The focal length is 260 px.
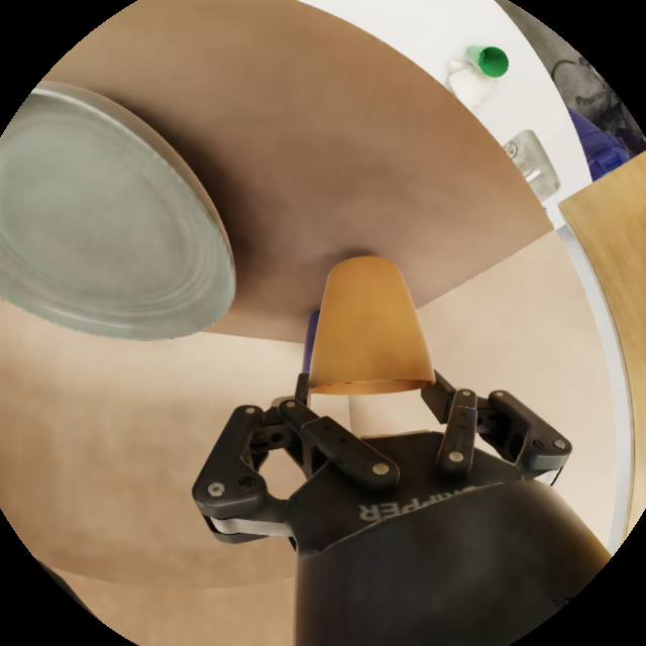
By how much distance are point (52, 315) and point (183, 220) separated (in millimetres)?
201

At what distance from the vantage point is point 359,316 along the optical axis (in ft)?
0.430

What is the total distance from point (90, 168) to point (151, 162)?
38mm

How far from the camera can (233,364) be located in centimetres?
30.6

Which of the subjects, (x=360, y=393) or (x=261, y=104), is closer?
(x=261, y=104)

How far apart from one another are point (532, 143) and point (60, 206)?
3.866ft

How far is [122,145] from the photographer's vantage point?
69 millimetres

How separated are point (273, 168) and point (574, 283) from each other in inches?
8.58

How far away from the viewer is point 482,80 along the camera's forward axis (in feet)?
0.984

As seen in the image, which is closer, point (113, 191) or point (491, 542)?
point (491, 542)

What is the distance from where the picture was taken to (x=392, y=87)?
0.069m

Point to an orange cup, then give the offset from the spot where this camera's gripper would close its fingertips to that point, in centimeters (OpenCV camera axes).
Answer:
(371, 323), offset (-0.4, -3.7, -4.1)

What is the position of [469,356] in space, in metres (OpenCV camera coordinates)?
(0.135, 0.031, 0.208)

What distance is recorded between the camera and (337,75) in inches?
2.56

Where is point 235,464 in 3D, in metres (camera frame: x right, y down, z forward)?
(-0.029, 0.047, 0.072)

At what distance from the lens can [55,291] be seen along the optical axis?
14.9 cm

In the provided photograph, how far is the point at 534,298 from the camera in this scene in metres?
0.156

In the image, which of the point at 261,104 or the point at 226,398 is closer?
the point at 261,104
